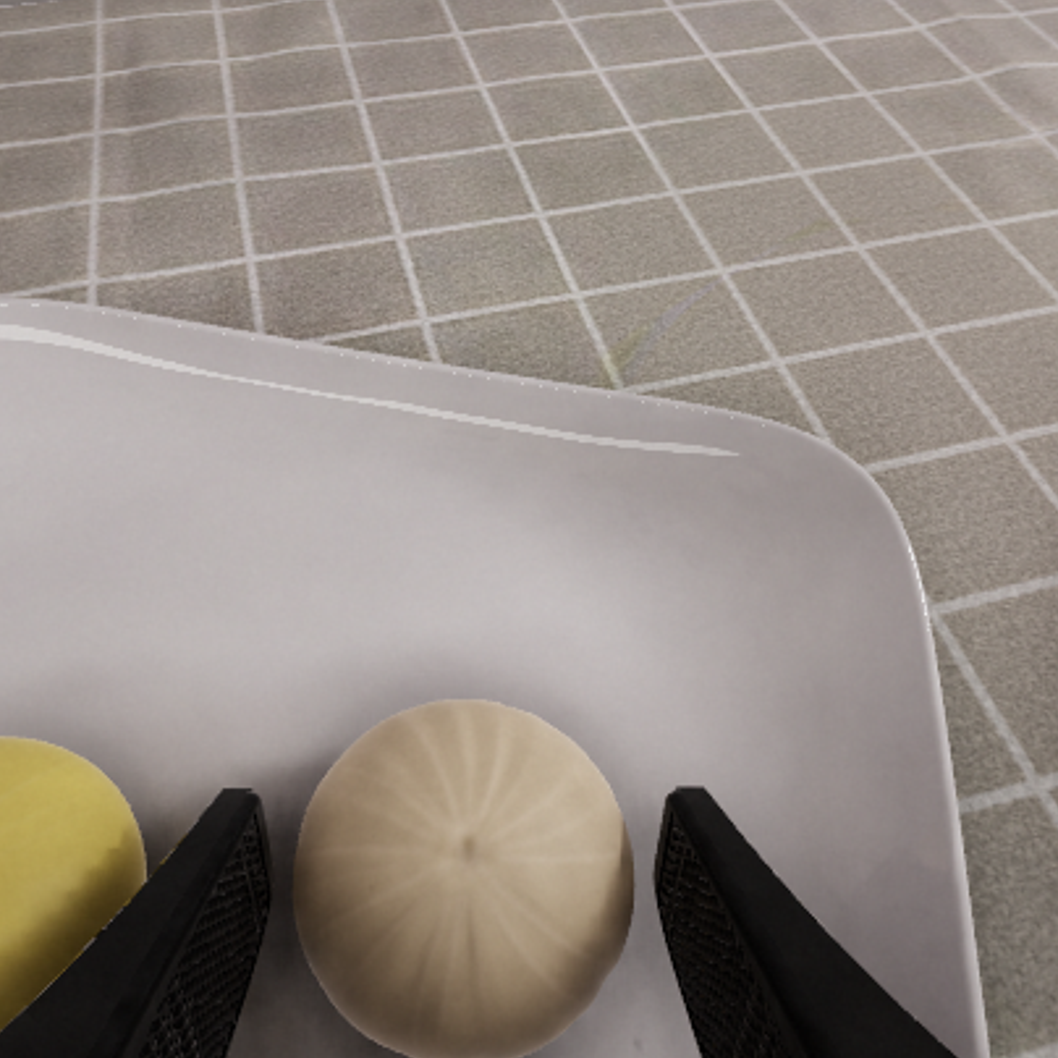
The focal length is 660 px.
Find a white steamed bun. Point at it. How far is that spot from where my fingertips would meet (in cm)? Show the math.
Where the fingertips would meet: pixel (464, 833), depth ≈ 10.5 cm
White steamed bun: pixel (428, 823), depth ≈ 8.7 cm
Ahead = object depth − fingertip depth = 8.7 − 10.5 = -1.8 cm
Right of the fingertips ≈ -0.5 cm
Down from the fingertips ≈ -0.9 cm
Total distance = √(ahead² + right² + down²) = √((-1.8)² + (-0.5)² + (-0.9)²) = 2.1 cm
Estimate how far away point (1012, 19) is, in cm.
27.9
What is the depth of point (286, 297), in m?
0.20
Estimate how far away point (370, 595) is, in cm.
14.5
